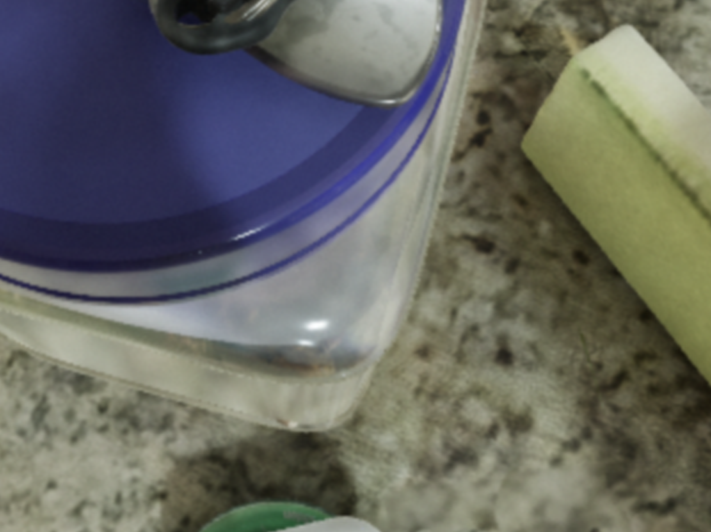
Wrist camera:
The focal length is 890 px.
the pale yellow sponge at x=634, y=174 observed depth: 26.6 cm.
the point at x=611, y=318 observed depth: 30.8 cm.
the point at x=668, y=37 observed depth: 33.8 cm.
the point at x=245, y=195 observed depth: 13.0 cm.
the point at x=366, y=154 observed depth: 13.3 cm.
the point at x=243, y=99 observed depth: 13.4 cm.
